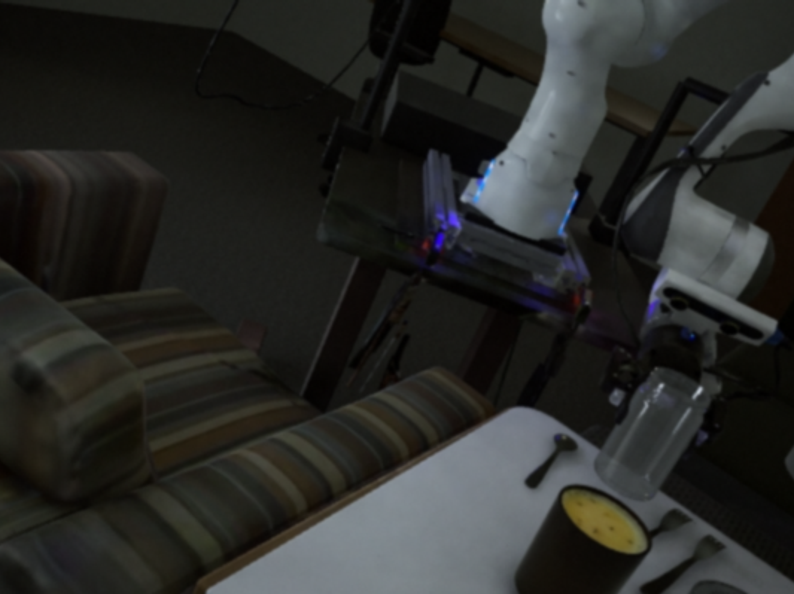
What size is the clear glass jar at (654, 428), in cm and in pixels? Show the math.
Physical span ≈ 15.0 cm
Opposite edges: (616, 491), (687, 376)
Apparent span = √((687 − 616)² + (491 − 376)²) = 135 px
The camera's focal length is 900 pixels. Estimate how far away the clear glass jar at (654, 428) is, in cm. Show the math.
Distance from the camera = focal length × physical span / apparent span = 900 × 15.0 / 135 = 100.0 cm
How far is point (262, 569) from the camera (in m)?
0.74
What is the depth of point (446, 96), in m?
2.06
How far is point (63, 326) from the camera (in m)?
0.79
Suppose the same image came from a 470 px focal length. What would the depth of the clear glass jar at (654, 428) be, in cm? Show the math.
Distance from the camera = focal length × physical span / apparent span = 470 × 15.0 / 135 = 52.2 cm
